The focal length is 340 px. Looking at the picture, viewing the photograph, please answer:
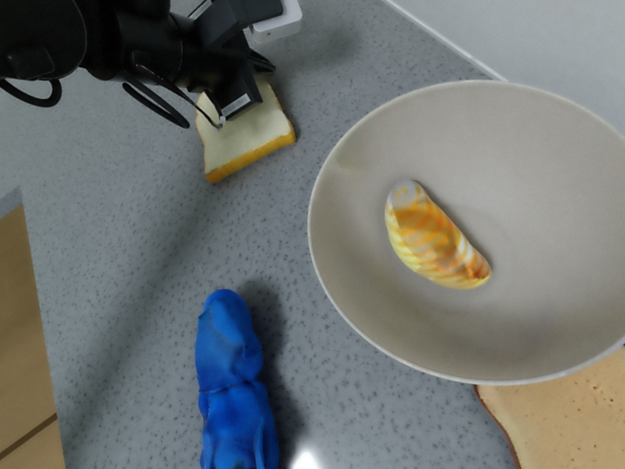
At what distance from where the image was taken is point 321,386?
27.7cm

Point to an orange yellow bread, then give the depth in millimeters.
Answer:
(407, 230), 254 millimeters

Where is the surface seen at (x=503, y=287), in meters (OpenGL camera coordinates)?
(0.146, -0.040, -0.258)

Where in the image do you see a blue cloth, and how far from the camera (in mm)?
(231, 333), 256 mm

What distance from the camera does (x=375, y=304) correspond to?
0.255 metres

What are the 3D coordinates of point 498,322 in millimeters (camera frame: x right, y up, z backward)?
(133, -62, -242)

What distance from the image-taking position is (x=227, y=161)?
370mm

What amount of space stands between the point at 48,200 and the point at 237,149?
0.960ft

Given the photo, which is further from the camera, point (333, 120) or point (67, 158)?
point (67, 158)

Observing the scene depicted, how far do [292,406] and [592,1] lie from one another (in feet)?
1.172

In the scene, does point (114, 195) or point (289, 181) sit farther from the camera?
point (114, 195)

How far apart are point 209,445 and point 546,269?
269 mm

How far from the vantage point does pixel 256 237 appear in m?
0.348

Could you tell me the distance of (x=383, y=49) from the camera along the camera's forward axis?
0.389 m

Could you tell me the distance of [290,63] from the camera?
0.426 m

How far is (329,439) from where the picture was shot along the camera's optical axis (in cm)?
26.2

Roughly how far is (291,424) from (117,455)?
6.56 inches

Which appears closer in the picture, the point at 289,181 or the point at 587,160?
the point at 587,160

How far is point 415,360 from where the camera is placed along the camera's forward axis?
186mm
